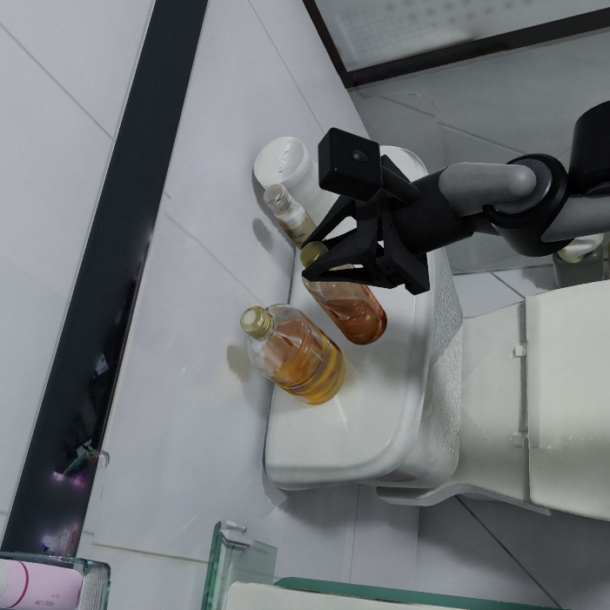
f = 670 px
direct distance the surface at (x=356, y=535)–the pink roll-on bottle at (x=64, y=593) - 70.3 centimeters.
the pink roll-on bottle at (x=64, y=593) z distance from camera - 37.3 centimeters.
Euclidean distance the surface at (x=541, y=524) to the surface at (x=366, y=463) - 73.6 centimeters.
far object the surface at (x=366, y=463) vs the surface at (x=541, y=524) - The surface at (x=541, y=524).
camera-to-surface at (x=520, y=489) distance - 95.0 centimeters.
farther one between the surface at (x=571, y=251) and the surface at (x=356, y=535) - The surface at (x=571, y=251).
